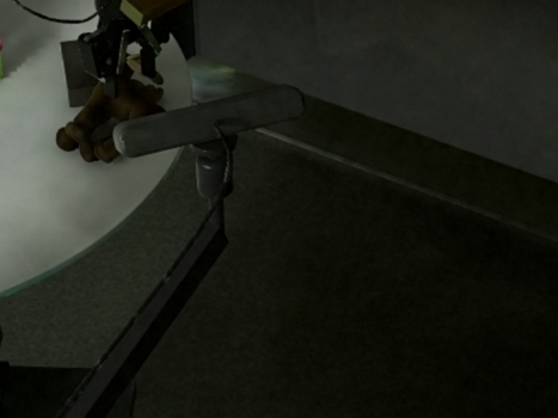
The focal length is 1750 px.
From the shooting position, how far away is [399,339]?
3.573 metres

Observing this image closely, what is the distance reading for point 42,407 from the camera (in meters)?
2.092

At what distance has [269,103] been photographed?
1581mm

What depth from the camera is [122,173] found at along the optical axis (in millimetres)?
2244

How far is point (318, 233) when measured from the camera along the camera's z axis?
151.50 inches

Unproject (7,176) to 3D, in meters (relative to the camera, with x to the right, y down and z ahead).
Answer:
(-0.349, -0.042, 2.243)

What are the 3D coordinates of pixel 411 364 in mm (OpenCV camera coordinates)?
(262, 309, 3514)

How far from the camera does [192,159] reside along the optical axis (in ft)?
13.365

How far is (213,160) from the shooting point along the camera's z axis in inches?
62.77

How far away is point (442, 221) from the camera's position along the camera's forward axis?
3874 millimetres

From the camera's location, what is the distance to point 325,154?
406.9 centimetres

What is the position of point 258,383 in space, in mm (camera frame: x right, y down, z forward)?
(-41, 345, 3477)
